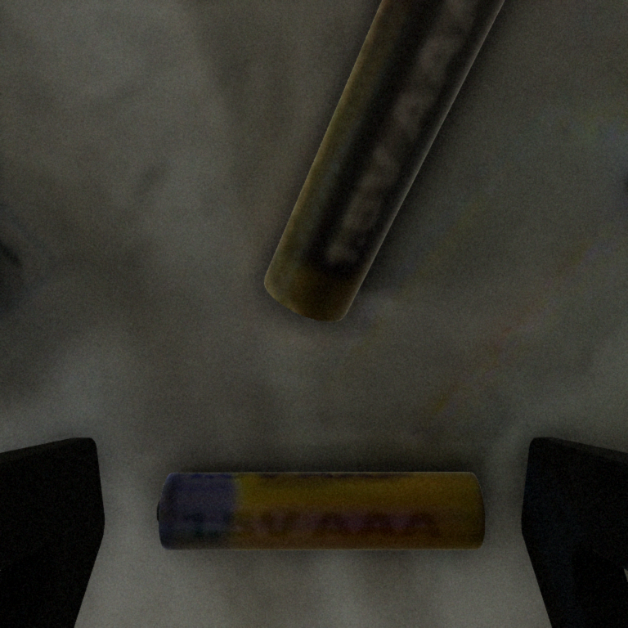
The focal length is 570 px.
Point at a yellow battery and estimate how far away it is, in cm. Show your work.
Position in the image: (277, 518)
Edges: (156, 511), (484, 511)
Span in the image = 484 - 156 = 328 px
True span: about 4.3 cm
Depth = focal length * true span / span in the image = 570 * 4.3 / 328 = 7.5 cm
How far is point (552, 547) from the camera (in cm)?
6.8
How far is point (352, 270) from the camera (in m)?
0.060
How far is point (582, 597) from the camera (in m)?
0.061
